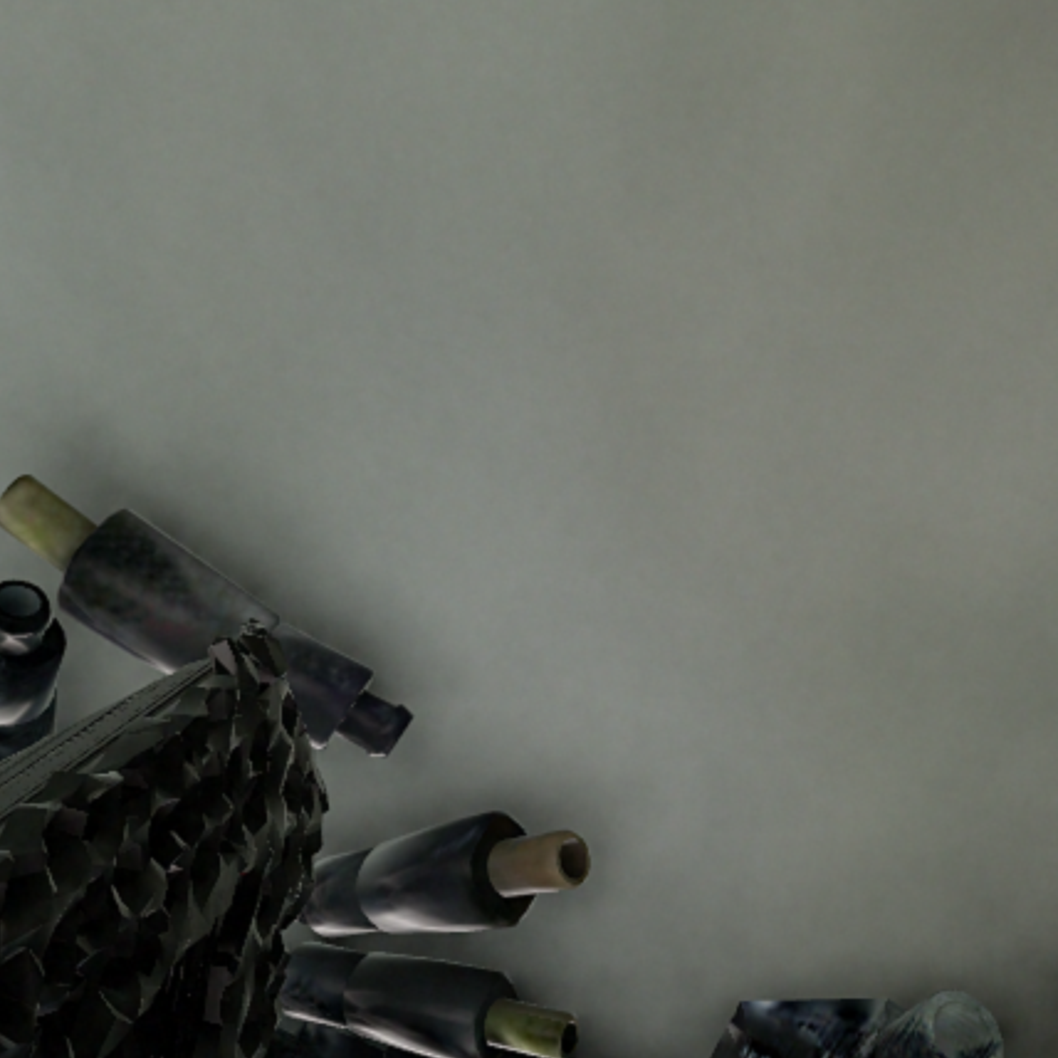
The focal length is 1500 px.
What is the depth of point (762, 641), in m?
0.203
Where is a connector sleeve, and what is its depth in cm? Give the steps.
Pixel: (322, 977)
Edges: (419, 1052), (442, 959)
Size in pixels = sqrt((442 - 419)^2 + (1052 - 959)^2) = 96 px
Physical size ≈ 1.7 cm
Distance = focal length * physical size / size in pixels = 1500 * 1.7 / 96 = 26.6 cm
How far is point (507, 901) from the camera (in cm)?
24.3
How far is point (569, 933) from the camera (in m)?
0.267
